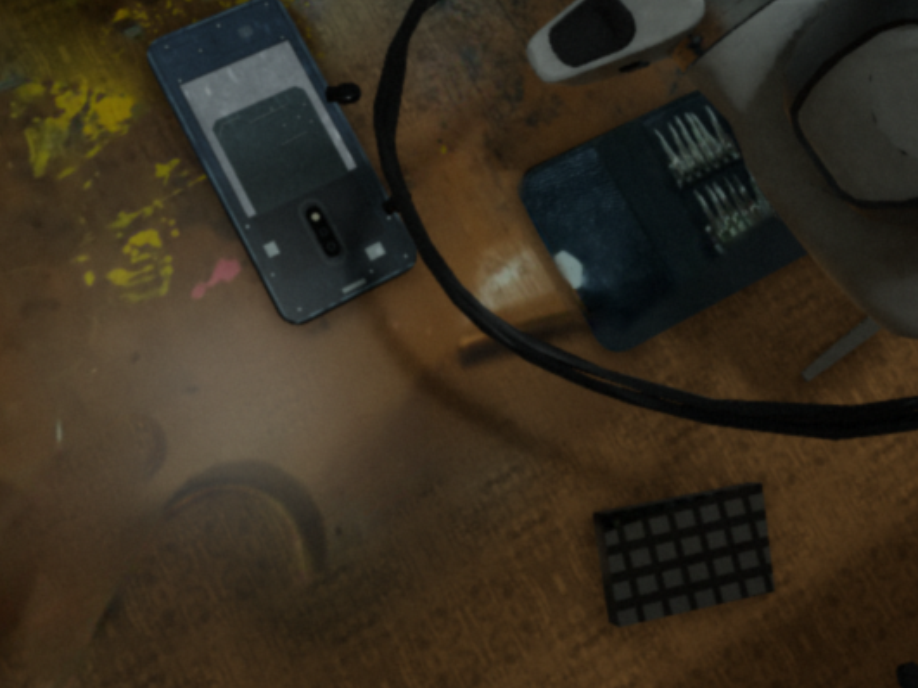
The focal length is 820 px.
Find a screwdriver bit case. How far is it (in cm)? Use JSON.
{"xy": [645, 249], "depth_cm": 44.8}
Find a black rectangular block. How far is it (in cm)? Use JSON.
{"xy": [683, 569], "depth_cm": 40.8}
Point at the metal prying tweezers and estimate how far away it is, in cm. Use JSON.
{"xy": [827, 360], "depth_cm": 45.0}
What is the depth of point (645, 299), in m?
0.442
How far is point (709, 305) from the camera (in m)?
0.447
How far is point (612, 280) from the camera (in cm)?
44.2
